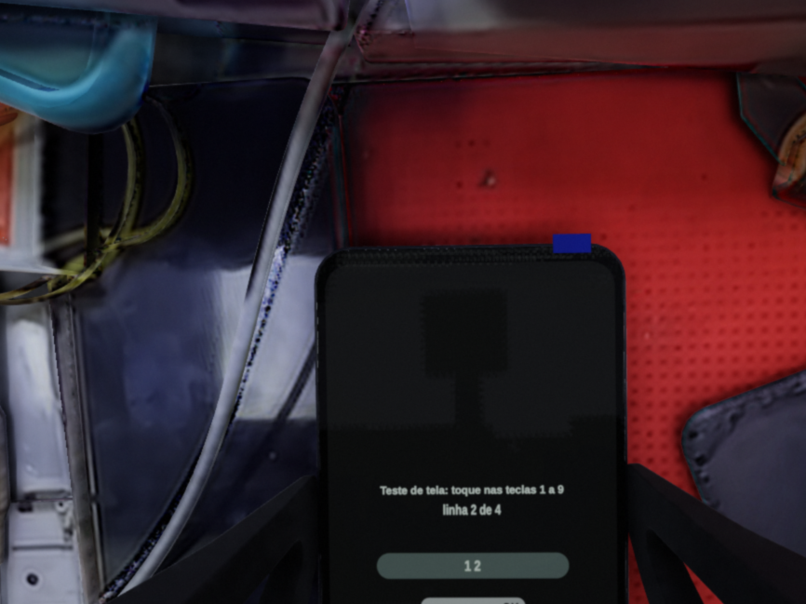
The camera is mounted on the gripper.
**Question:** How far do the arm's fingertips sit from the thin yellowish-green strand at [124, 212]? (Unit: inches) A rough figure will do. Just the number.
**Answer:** 5

